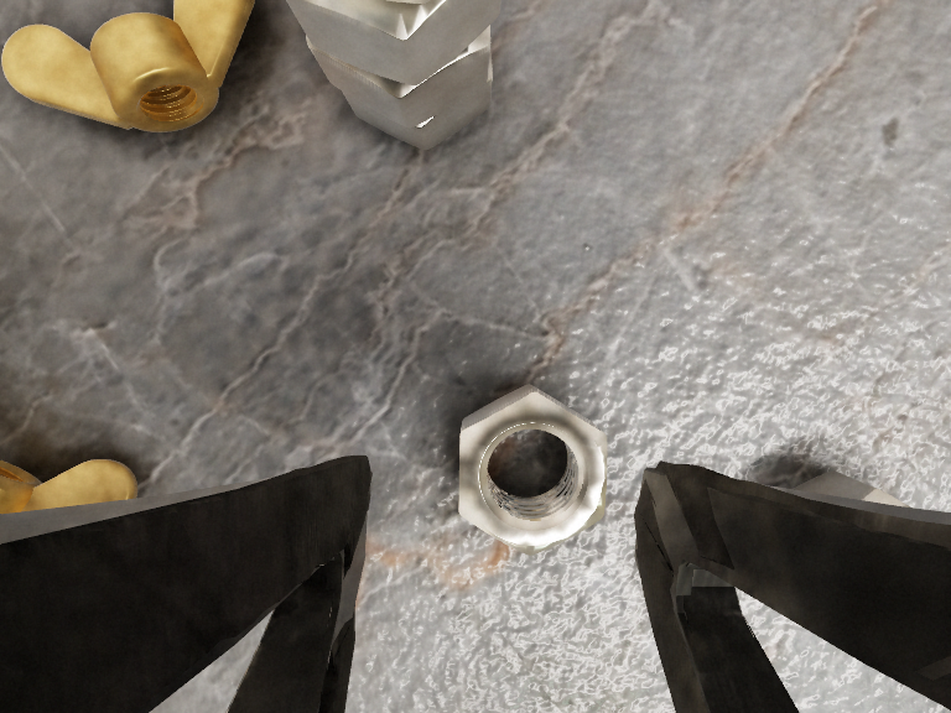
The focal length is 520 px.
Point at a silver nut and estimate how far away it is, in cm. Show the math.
Pixel: (559, 510)
Edges: (531, 555), (535, 387)
Size in the image = √((535 − 531)² + (555 − 387)²) = 168 px
Actual size ≈ 2.7 cm
Distance = focal length × actual size ÷ size in the image = 520 × 2.7 ÷ 168 = 8.4 cm
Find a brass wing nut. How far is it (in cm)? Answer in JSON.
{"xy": [187, 64], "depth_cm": 7.9}
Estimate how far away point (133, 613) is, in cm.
2.1
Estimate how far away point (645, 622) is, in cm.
9.8
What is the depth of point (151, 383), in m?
0.095
